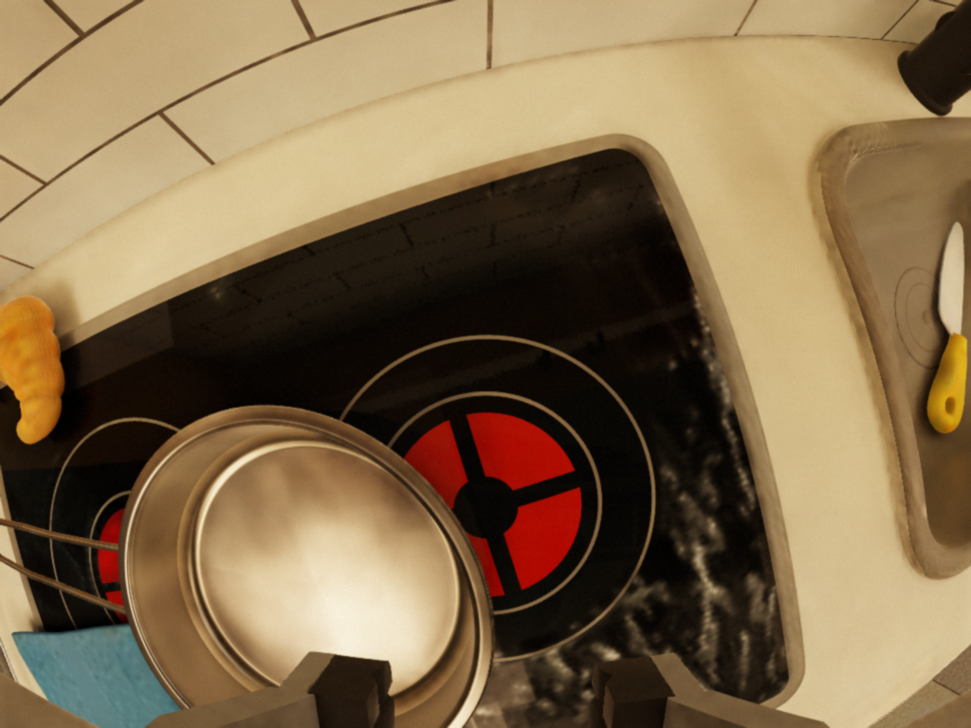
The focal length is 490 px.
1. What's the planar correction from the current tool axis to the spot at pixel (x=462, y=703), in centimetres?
The alignment correction needed for the spot at pixel (x=462, y=703) in the gripper's frame is 0.7 centimetres to the left and 1.4 centimetres down.
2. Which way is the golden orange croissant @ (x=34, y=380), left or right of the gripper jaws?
In the photo, the golden orange croissant @ (x=34, y=380) is found to the left of the gripper.
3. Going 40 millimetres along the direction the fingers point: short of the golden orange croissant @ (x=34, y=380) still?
No.
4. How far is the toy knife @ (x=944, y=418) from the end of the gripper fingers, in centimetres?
The separation between the fingertips and the toy knife @ (x=944, y=418) measures 26.4 centimetres.
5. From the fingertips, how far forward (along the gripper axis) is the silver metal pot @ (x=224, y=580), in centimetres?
The forward distance from the fingertips along the tool axis to the silver metal pot @ (x=224, y=580) is 4.3 centimetres.
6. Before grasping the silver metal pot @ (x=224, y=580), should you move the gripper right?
No.
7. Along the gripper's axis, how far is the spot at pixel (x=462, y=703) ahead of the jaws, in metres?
In the gripper's forward direction, the gap from the tips to the spot at pixel (x=462, y=703) measures 0.017 metres.
